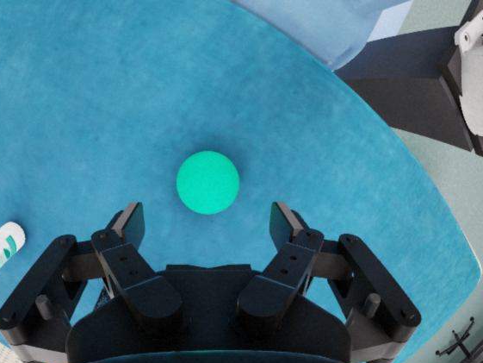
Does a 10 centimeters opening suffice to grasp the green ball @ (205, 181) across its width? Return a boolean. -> True
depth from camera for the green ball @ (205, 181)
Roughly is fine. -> 19 centimeters.
